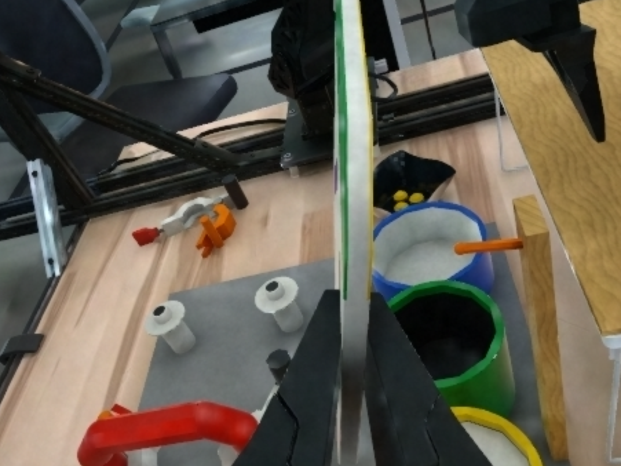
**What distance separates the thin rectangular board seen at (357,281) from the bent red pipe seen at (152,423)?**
about 12.4 in

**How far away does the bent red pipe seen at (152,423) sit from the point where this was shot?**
about 14.9 in

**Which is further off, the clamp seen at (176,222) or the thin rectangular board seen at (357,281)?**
the clamp

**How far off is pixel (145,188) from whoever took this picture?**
about 31.9 in

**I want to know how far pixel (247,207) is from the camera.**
about 28.8 in

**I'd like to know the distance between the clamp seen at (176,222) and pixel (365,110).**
about 25.4 in

